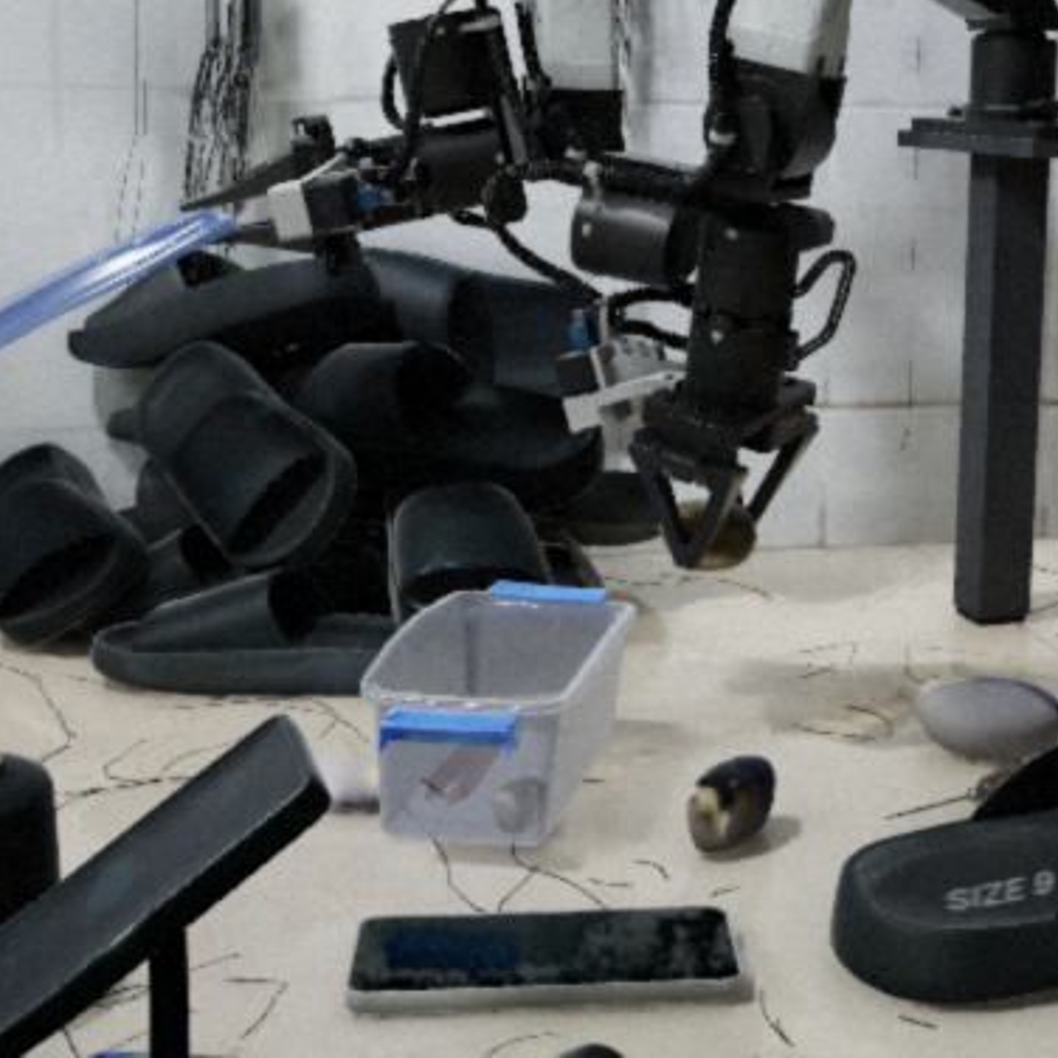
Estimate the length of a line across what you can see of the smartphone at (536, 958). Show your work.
True size ~ 16.7 cm
Edges: (349, 966), (739, 951)
Size in the image = sqrt((739 - 349)**2 + (966 - 951)**2) = 390 px
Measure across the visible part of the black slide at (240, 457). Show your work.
True size ~ 9.5 cm
Edges: (189, 509), (290, 408)
Size in the image = sqrt((290 - 189)**2 + (509 - 408)**2) = 143 px
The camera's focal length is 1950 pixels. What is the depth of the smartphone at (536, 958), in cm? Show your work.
Depth = focal length * true size / size in the image = 1950 * 16.7 / 390 = 83.5 cm
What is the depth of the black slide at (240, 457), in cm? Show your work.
Depth = focal length * true size / size in the image = 1950 * 9.5 / 143 = 129.5 cm
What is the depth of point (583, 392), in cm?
115.7
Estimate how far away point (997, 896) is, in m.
0.882
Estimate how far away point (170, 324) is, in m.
1.425
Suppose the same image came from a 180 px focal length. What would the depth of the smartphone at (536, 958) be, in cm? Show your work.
Depth = focal length * true size / size in the image = 180 * 16.7 / 390 = 7.7 cm
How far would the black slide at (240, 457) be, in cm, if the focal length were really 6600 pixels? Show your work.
Depth = focal length * true size / size in the image = 6600 * 9.5 / 143 = 438.5 cm
